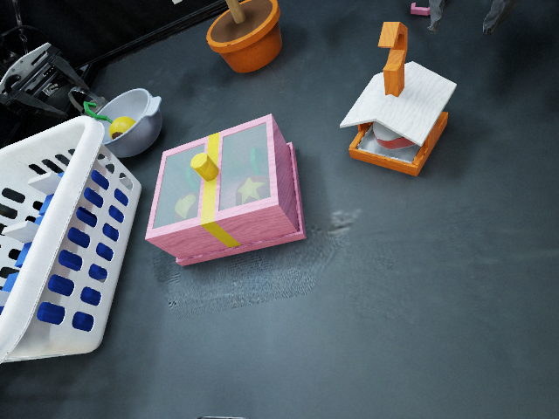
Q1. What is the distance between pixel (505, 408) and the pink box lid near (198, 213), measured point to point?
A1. It's about 26.3 centimeters.

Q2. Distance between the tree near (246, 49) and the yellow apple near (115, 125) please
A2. ~22.9 centimeters

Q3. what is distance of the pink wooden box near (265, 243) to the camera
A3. It's roughly 29.6 centimeters from the lens.

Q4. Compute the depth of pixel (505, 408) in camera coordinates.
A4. Approximately 18.3 centimeters.

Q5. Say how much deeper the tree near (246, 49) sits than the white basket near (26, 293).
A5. By about 20.9 centimeters.

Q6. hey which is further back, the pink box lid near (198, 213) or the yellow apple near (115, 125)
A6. Probably the yellow apple.

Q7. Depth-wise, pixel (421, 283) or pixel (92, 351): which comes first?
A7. Pixel (421, 283) is closer.

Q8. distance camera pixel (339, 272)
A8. Maybe 26.3 centimeters.

